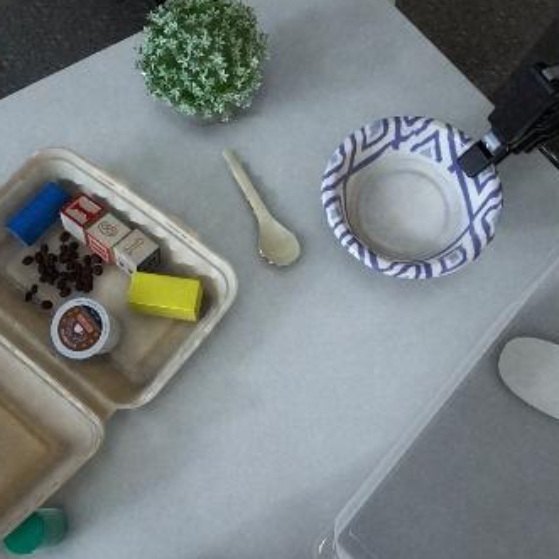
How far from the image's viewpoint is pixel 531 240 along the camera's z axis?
56.1cm

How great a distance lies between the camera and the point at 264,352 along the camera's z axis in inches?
19.73

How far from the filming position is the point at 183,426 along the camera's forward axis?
47.2 centimetres

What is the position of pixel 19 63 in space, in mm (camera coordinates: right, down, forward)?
(-723, -600, 1510)

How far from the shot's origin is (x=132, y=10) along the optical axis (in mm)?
1603

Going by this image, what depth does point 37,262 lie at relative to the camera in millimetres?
508

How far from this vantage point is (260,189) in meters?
0.564

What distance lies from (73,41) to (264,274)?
4.416ft

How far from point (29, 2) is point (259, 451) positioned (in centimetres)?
163.9

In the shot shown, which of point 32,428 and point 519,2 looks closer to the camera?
point 32,428

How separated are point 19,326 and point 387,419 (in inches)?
12.85

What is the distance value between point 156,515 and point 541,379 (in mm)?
354

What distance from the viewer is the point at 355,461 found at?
471 mm

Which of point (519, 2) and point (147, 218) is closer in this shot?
point (147, 218)

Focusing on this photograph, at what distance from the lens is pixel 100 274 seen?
0.508 metres

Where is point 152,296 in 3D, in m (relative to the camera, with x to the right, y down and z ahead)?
(-0.111, 0.015, 0.476)

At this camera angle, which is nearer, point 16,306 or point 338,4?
point 16,306
